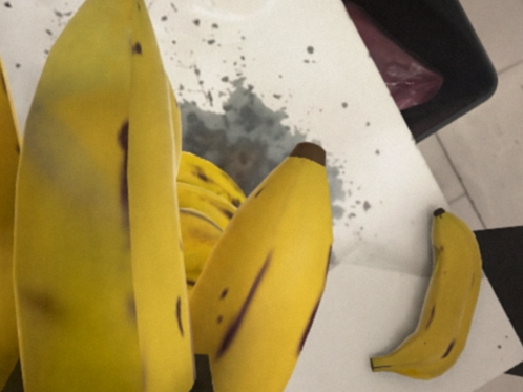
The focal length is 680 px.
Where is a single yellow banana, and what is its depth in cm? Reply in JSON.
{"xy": [450, 339], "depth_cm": 51.6}
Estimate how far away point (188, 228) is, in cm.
38.8
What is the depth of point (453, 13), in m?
0.960
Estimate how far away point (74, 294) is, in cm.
12.3
